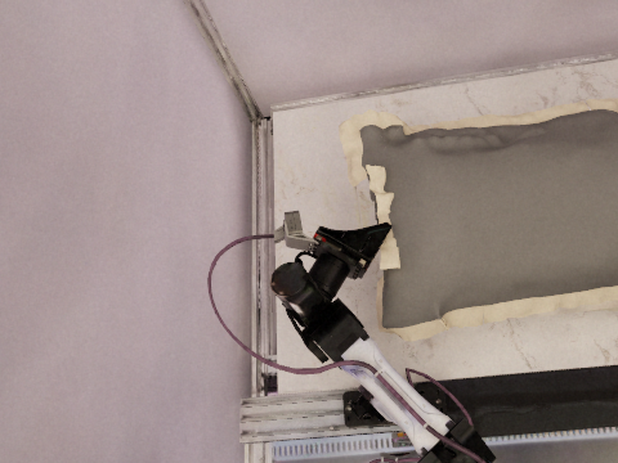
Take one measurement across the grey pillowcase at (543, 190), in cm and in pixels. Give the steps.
Real span ≈ 38.6 cm
Endpoints: (536, 110), (554, 310)
Span in the image = √((554 - 536)² + (310 - 110)²) = 201 px
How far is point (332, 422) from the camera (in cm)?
126.3
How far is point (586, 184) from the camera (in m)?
1.019
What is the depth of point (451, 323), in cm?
105.9
